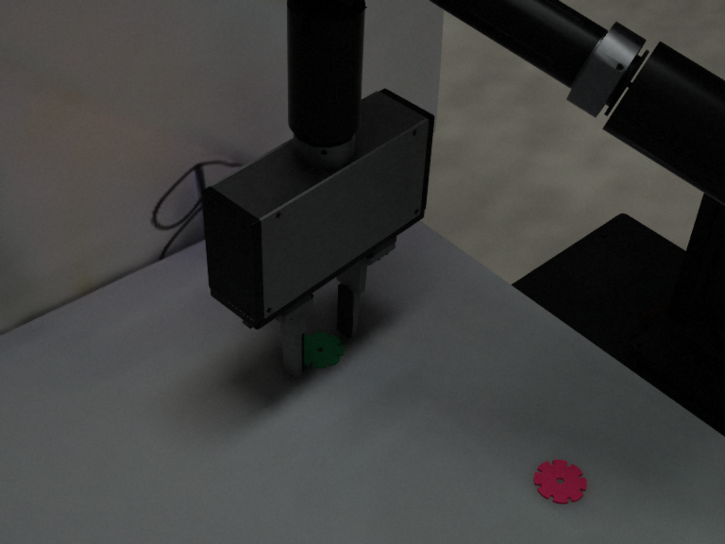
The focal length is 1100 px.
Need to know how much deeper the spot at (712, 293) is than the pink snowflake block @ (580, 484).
About 21.6 inches.
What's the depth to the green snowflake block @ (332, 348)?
It's about 30.6 inches away.
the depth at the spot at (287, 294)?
Around 26.2 inches.
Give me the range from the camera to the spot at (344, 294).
Somewhere near 29.9 inches.
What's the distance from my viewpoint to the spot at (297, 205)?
Roughly 24.7 inches.
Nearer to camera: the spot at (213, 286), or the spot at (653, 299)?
The spot at (213, 286) is closest.
